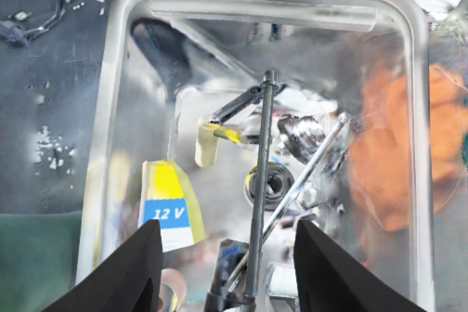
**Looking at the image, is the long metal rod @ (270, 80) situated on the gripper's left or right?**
right

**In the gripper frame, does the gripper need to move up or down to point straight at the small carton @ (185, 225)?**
down

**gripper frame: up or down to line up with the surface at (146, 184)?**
down

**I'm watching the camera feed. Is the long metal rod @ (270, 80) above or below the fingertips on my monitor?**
above

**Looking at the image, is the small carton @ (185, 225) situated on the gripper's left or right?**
left

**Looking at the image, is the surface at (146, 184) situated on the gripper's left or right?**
left

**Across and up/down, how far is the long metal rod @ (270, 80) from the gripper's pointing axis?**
0.036 m right; 0.017 m down

